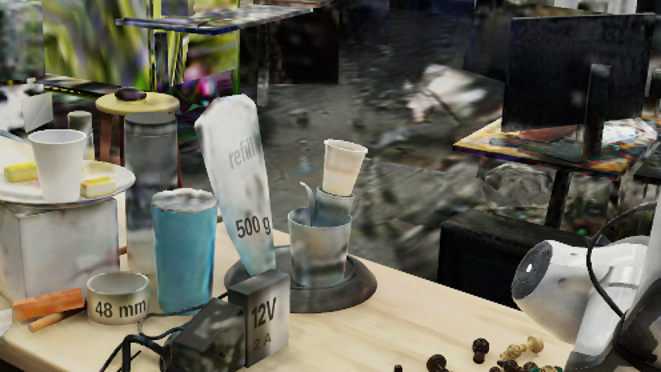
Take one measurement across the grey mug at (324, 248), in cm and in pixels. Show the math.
Actual span ≈ 9.0 cm
Endpoints: (290, 244), (347, 252)
Span in pixels = √((347 - 290)² + (252 - 244)²) = 58 px
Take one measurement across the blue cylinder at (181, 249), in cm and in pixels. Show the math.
Actual span ≈ 8.9 cm
Endpoints: (154, 252), (215, 247)
Span in pixels = √((215 - 154)² + (252 - 247)²) = 61 px
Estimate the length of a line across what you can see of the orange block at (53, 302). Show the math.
Actual span ≈ 9.9 cm
Endpoints: (14, 311), (83, 296)
Span in pixels = √((83 - 14)² + (311 - 296)²) = 71 px
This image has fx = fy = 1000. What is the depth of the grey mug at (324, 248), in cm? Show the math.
Distance = focal length · actual span / span in pixels = 1000 · 9.0 / 58 = 155.2 cm
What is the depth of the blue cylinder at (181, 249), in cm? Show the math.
Distance = focal length · actual span / span in pixels = 1000 · 8.9 / 61 = 145.9 cm
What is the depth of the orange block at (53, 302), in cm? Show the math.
Distance = focal length · actual span / span in pixels = 1000 · 9.9 / 71 = 139.4 cm
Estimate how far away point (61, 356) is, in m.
1.371
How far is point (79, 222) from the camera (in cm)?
148.8
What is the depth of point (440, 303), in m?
1.612
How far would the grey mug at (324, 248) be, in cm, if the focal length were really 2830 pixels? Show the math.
Distance = focal length · actual span / span in pixels = 2830 · 9.0 / 58 = 439.1 cm
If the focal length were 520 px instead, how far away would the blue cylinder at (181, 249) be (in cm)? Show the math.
Distance = focal length · actual span / span in pixels = 520 · 8.9 / 61 = 75.9 cm
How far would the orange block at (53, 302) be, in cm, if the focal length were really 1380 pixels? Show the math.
Distance = focal length · actual span / span in pixels = 1380 · 9.9 / 71 = 192.4 cm
